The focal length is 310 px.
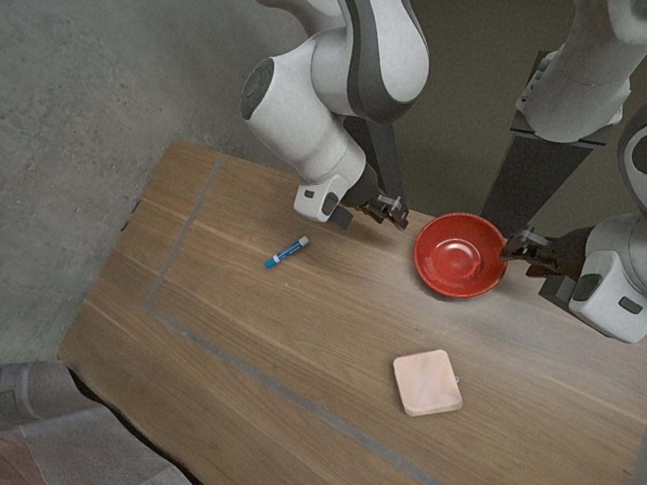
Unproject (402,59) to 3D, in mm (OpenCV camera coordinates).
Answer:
(76, -176, 297)

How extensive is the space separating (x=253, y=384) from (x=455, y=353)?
0.43 meters

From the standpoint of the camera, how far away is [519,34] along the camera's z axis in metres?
1.67

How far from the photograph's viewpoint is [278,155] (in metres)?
0.40

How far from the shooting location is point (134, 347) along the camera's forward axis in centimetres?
81.6

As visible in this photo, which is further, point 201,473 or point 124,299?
point 124,299

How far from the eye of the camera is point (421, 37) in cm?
30.8

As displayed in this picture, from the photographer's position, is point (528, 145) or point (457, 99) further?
point (457, 99)

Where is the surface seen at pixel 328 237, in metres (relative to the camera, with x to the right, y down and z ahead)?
(0.011, -0.013, 0.732)

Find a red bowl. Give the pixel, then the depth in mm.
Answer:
(453, 240), 639 mm

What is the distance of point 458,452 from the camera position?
0.54 metres

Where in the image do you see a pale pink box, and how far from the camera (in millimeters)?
(438, 388), 533 millimeters

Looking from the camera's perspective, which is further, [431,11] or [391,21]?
[431,11]

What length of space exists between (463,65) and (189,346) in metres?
1.92

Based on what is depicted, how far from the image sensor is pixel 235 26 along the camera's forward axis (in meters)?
1.05

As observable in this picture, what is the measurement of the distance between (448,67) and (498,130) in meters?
0.49

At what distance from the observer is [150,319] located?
82.5 cm

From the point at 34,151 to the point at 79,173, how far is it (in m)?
0.10

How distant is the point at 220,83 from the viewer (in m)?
1.08
